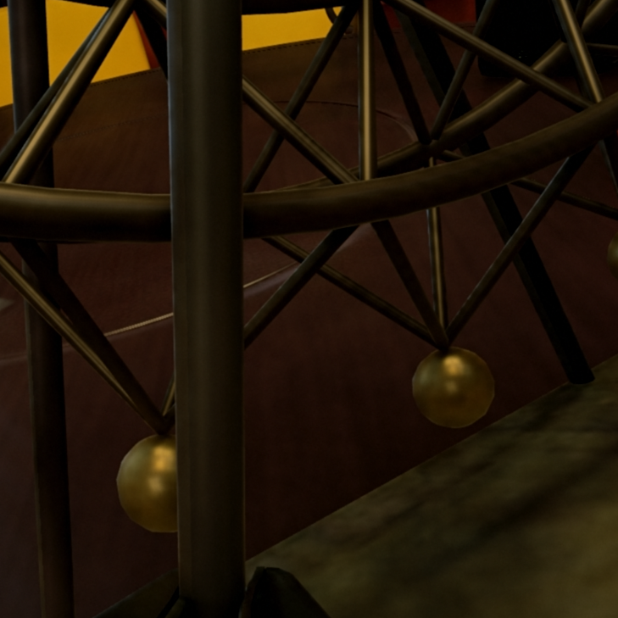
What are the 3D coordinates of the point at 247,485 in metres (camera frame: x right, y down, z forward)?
(-0.021, 0.059, 0.245)

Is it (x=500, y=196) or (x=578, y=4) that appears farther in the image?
(x=500, y=196)

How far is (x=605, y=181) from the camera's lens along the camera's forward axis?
422 mm

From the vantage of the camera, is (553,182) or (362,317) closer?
(553,182)

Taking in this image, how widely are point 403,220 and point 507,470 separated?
10.33 inches

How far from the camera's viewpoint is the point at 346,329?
0.327 metres

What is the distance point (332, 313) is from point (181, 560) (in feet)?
0.901

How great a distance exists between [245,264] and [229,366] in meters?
0.343

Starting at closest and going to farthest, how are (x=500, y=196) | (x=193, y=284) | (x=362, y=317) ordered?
1. (x=193, y=284)
2. (x=500, y=196)
3. (x=362, y=317)

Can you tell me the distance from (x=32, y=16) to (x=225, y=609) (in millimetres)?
106

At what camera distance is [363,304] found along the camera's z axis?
1.128 feet

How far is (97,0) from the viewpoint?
0.305 ft

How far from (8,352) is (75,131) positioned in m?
0.490

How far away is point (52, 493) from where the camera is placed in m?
0.135

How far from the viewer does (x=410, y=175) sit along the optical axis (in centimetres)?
9.5

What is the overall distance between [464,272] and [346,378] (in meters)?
0.096

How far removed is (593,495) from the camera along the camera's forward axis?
15.7 cm

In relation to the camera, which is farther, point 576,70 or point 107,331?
point 107,331

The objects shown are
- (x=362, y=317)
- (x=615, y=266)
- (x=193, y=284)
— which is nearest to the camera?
(x=193, y=284)

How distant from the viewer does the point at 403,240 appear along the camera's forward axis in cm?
39.9

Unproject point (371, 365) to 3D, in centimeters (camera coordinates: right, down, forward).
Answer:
(2.5, 2.3, 29.8)

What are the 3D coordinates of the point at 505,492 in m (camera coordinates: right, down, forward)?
(0.044, 0.041, 0.166)

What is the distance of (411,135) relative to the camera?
56.6cm
